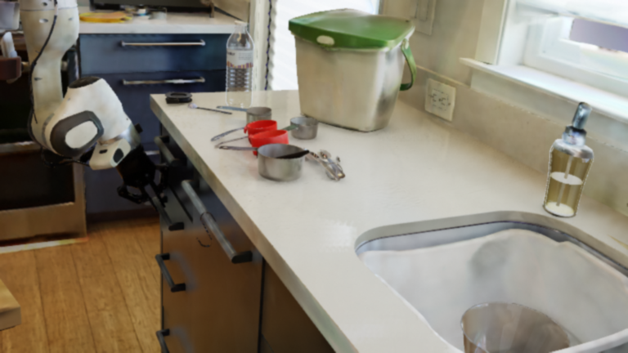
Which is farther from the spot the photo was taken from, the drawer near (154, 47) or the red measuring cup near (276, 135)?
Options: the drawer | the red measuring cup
the drawer
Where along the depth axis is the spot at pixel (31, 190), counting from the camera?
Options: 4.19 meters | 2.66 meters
2.66 meters
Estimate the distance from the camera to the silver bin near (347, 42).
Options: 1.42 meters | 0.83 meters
1.42 meters
